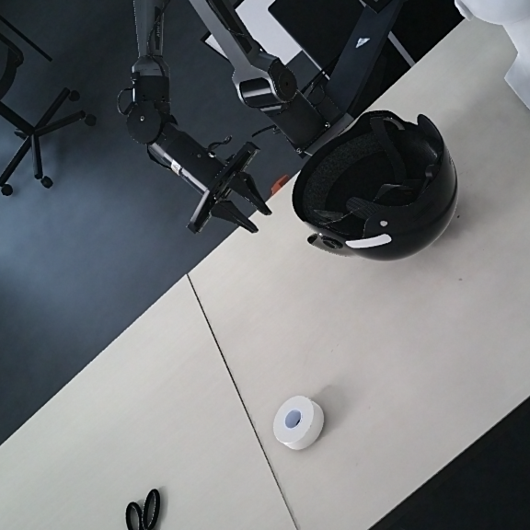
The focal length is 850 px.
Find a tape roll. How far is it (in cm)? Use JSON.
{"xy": [293, 434], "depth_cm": 120.7}
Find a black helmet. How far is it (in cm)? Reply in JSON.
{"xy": [382, 172], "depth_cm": 133.7}
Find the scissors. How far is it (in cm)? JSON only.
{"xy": [144, 518], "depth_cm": 132.4}
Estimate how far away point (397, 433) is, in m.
1.131
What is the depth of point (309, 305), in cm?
136.5
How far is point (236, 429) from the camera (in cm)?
131.5
